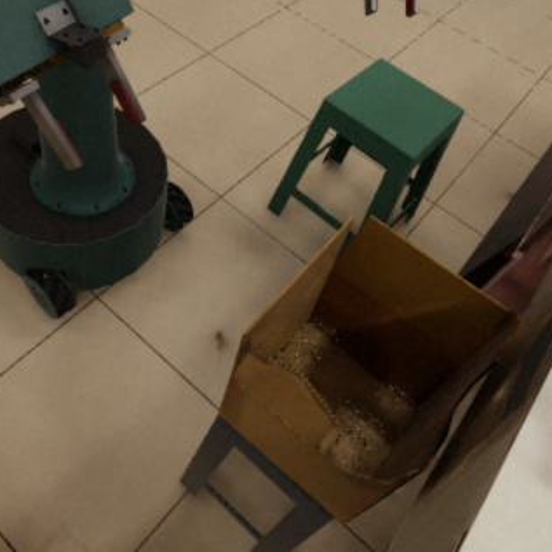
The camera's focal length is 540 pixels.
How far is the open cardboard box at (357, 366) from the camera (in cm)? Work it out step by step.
True span ≈ 35.3 cm
Edges: (285, 472), (433, 257)
Span in pixels = √((433 − 285)² + (472 − 257)²) = 261 px
Distance = focal length × true span / span in pixels = 540 × 35.3 / 261 = 73.0 cm
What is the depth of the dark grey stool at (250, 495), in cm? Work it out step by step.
True span ≈ 23.2 cm
Edges: (198, 449), (302, 542)
Span in pixels = √((302 − 198)² + (542 − 449)²) = 140 px
Distance = focal length × true span / span in pixels = 540 × 23.2 / 140 = 89.5 cm
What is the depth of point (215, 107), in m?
1.941
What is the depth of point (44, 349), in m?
1.347
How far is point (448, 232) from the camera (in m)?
1.748
